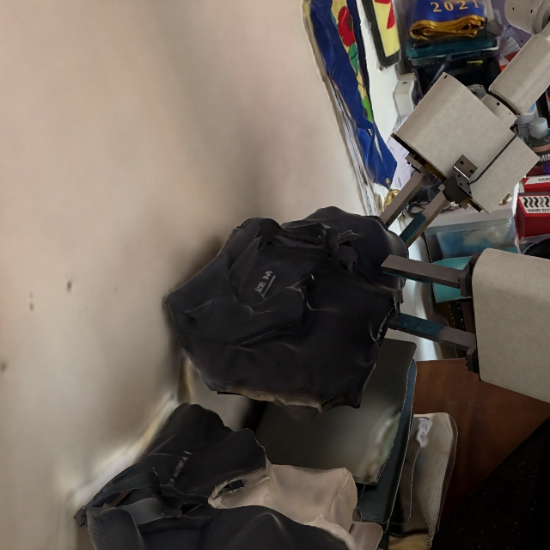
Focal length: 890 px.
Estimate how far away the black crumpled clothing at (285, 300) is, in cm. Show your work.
Real span ≈ 19.9 cm
Opposite edges: (197, 272), (385, 333)
Span in the image = √((385 − 197)² + (333 − 272)²) = 198 px
Depth = focal length × real span ÷ span in the image = 890 × 19.9 ÷ 198 = 89.4 cm
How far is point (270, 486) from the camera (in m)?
0.767
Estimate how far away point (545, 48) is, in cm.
98.9
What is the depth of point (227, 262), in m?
0.912
